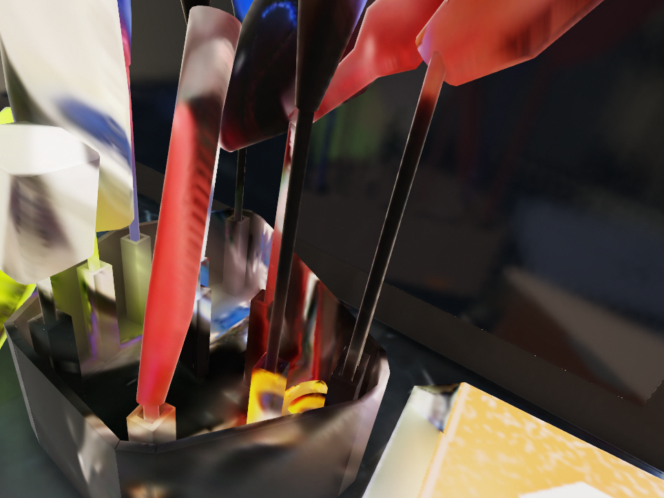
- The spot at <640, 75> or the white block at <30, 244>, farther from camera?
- the spot at <640, 75>
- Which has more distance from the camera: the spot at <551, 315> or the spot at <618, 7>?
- the spot at <551, 315>
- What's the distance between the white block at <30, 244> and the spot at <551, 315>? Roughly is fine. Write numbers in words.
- twenty-one centimetres
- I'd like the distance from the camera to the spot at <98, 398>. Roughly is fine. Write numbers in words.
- eighteen centimetres
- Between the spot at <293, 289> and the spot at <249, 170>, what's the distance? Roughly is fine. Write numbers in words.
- ten centimetres
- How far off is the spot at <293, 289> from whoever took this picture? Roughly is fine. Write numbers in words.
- twenty-two centimetres
